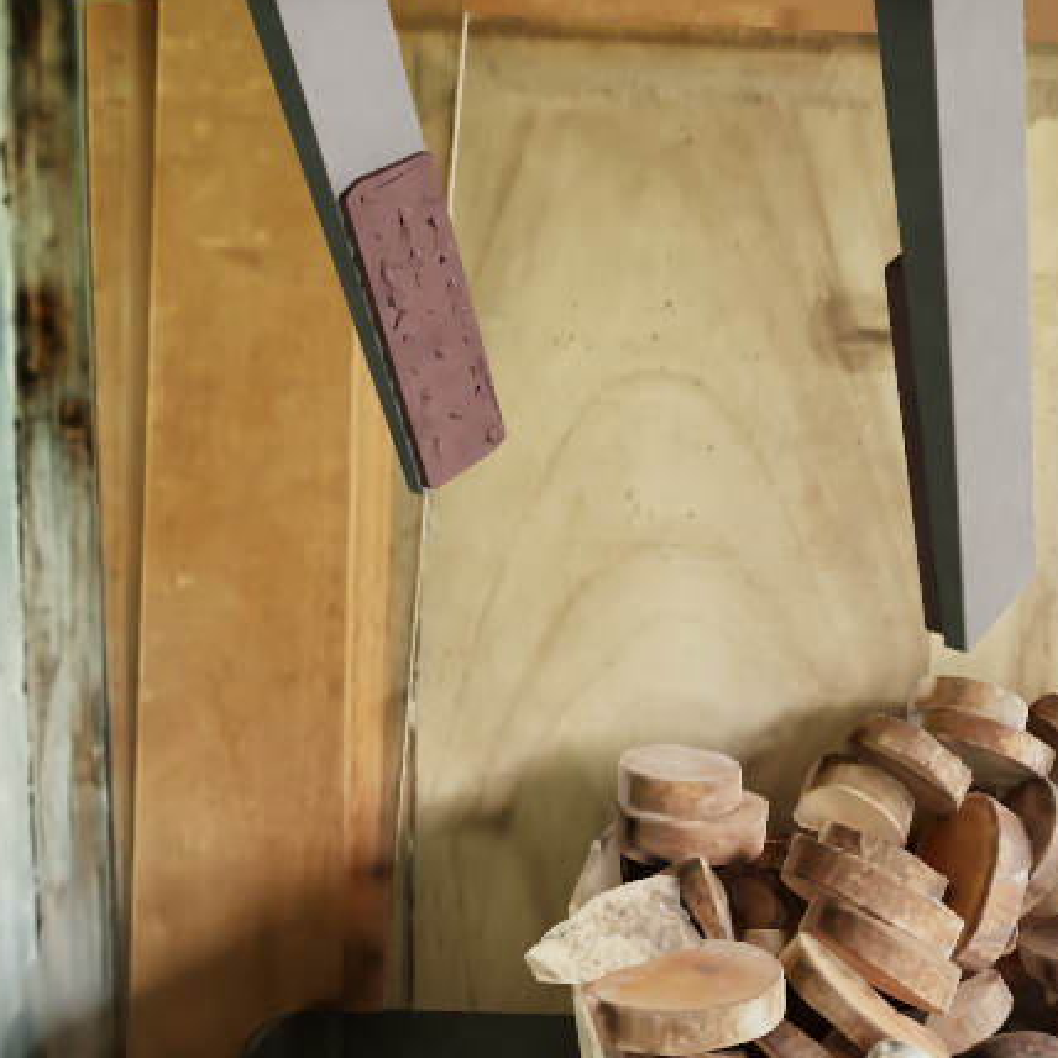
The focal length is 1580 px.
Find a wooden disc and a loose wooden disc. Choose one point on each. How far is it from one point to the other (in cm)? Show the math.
Wooden disc: at (690, 784), depth ~ 75.0 cm
Loose wooden disc: at (881, 896), depth ~ 68.7 cm
Difference in the image plane ~ 8.9 cm
Depth difference = 75.0 - 68.7 = 6.3 cm
Distance = sqrt(difference in the image plane**2 + depth difference**2) = sqrt(8.9**2 + 6.3**2) = 10.9 cm
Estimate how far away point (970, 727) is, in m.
0.76
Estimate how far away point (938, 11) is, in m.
0.16
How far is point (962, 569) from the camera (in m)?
0.20
